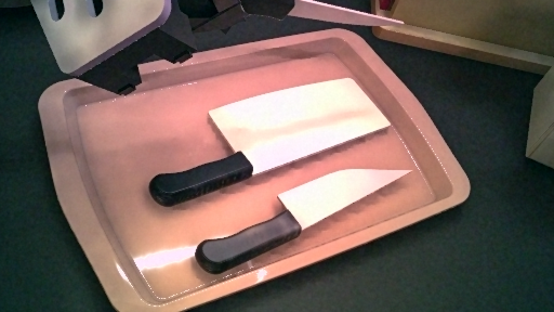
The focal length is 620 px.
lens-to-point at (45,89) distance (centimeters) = 35.8
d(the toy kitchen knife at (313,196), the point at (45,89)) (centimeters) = 16.5
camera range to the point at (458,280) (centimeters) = 34.2
